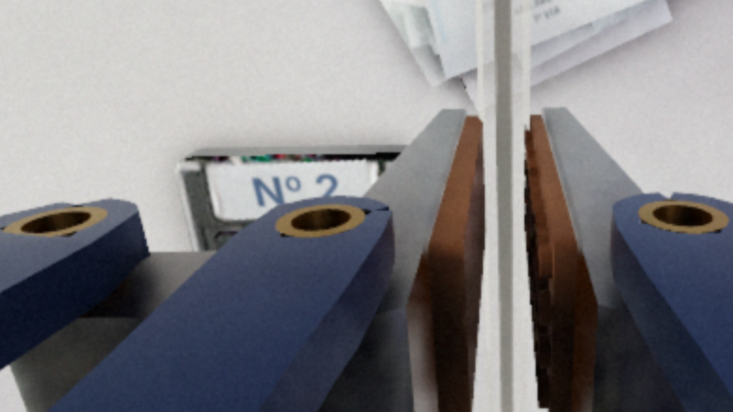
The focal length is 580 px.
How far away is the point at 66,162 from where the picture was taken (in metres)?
0.267

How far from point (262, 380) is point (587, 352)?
0.026 m

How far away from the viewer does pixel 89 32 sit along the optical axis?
0.245 metres

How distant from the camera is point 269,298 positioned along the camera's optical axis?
0.106ft

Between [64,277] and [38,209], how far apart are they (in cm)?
1.2

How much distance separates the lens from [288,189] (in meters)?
0.240

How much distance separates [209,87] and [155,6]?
0.032 metres

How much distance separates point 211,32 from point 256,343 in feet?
0.739

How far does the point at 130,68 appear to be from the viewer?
247 mm

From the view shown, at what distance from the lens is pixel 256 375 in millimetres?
26

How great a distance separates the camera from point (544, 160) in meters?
0.069

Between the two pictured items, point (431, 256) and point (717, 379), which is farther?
point (431, 256)

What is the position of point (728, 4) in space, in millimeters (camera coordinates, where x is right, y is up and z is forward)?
(137, 77, 198)

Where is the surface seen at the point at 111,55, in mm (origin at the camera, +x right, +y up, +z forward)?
(-90, 56, 247)

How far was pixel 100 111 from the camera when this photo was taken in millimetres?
256

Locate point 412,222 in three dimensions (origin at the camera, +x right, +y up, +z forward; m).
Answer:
(0.004, -0.002, 0.052)

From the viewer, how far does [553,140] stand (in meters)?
0.075

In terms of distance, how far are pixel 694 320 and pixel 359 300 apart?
0.060 ft
